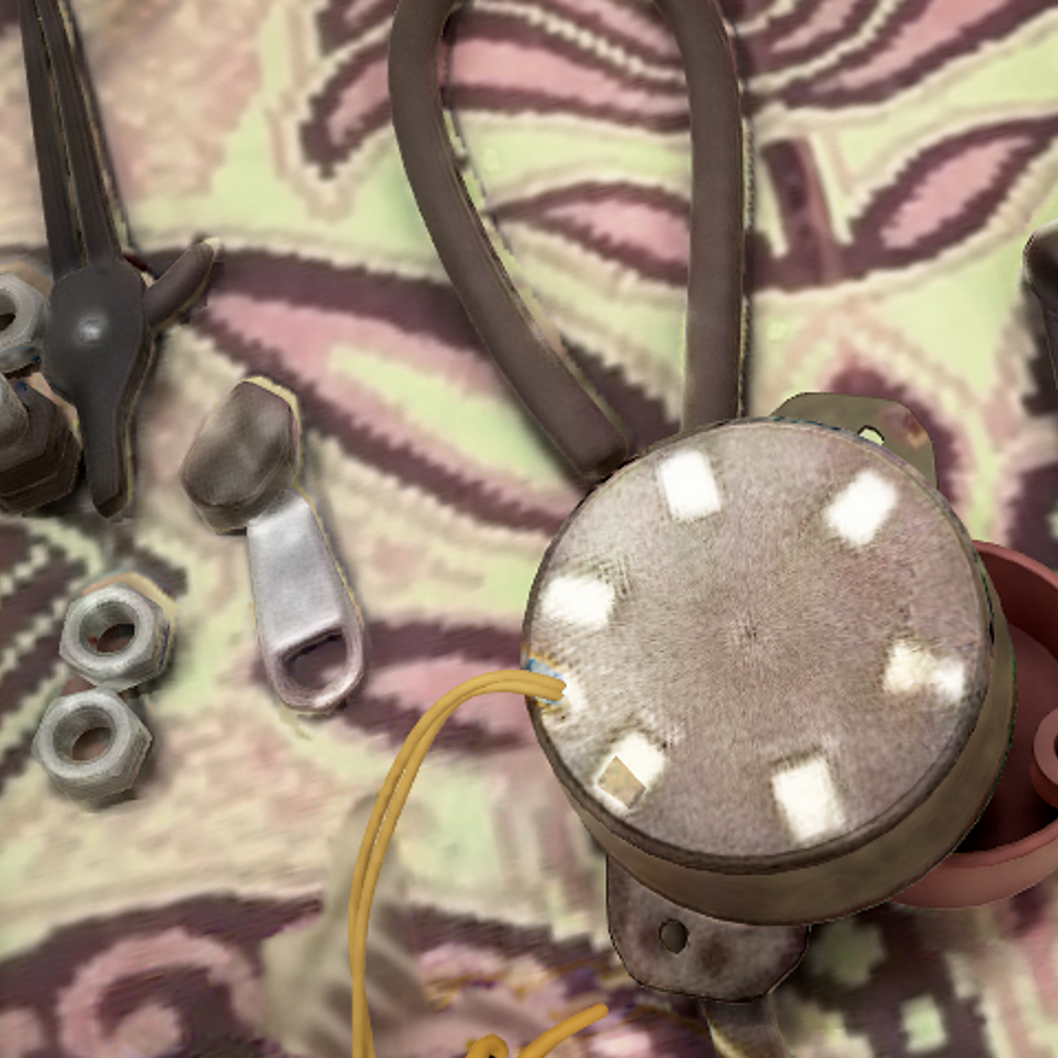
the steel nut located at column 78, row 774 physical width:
1.2 cm
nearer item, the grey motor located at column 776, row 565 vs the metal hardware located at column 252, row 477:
the grey motor
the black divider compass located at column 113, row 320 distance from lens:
25.8 cm
